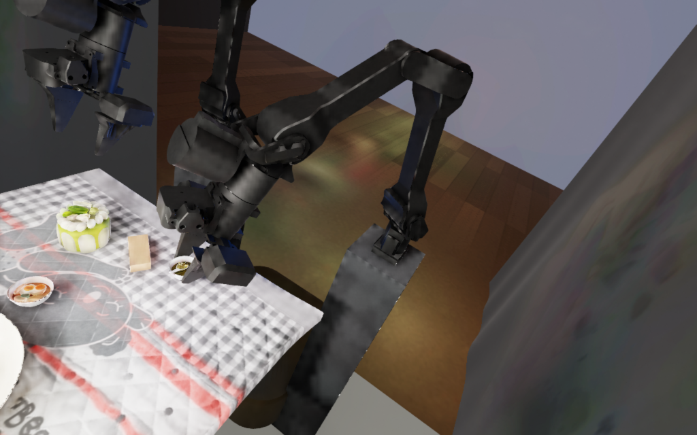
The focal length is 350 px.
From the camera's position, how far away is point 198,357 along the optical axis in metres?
0.451

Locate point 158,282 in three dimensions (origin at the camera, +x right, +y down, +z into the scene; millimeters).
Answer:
(-281, 96, 519)

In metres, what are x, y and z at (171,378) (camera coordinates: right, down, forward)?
(-0.213, 0.193, 0.421)

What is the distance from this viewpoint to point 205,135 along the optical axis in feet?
1.248

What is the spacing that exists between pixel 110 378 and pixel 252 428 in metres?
0.834

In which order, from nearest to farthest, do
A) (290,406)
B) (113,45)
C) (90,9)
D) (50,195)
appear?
(90,9)
(113,45)
(50,195)
(290,406)

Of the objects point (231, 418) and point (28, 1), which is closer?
point (28, 1)

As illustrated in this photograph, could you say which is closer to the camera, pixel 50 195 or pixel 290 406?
pixel 50 195

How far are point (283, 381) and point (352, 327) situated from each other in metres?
0.399

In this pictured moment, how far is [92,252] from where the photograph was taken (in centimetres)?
52.3

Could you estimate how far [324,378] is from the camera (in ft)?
3.063

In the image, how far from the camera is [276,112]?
0.430 m

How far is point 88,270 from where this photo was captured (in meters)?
0.497

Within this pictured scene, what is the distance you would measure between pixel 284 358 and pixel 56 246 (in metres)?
0.758

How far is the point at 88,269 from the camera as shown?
499mm

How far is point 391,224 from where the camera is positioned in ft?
2.356

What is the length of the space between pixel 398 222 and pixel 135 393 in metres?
0.464

